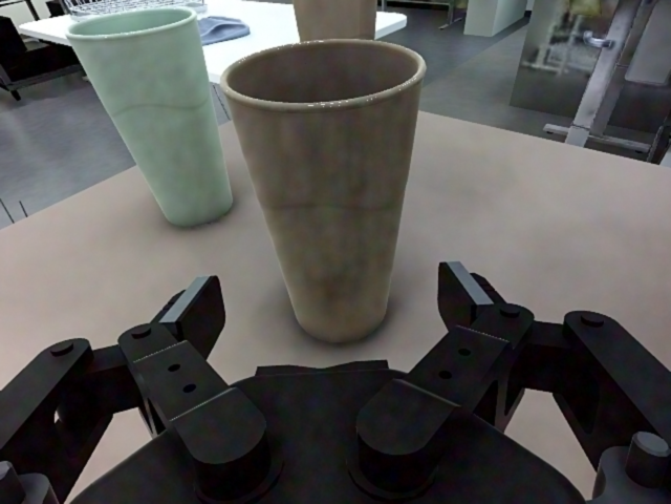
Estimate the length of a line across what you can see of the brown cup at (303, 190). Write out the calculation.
Physical span ≈ 13.7 cm
Edge pixels: (287, 290), (328, 39)
Apparent span = √((328 - 287)² + (290 - 39)²) = 254 px
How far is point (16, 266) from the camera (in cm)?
32.5
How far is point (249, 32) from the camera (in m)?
0.936
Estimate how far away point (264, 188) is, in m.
0.172
